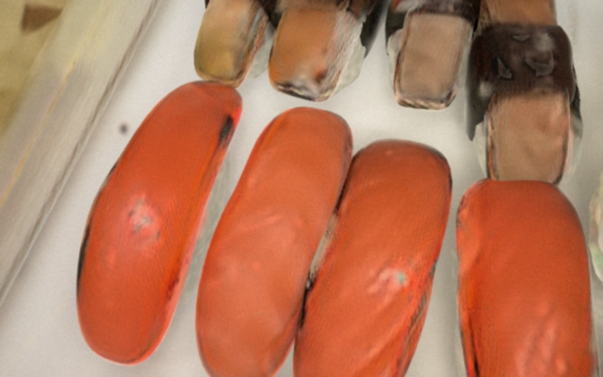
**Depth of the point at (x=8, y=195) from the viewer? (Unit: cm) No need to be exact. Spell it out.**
Fifteen centimetres

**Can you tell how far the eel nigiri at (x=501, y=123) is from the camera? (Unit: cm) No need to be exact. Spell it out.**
Thirteen centimetres

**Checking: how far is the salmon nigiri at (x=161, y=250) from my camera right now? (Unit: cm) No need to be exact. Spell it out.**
Twelve centimetres

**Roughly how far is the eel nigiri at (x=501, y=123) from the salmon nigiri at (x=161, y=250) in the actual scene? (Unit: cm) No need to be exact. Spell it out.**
Eight centimetres

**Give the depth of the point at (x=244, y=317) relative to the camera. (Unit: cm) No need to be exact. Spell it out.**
Twelve centimetres

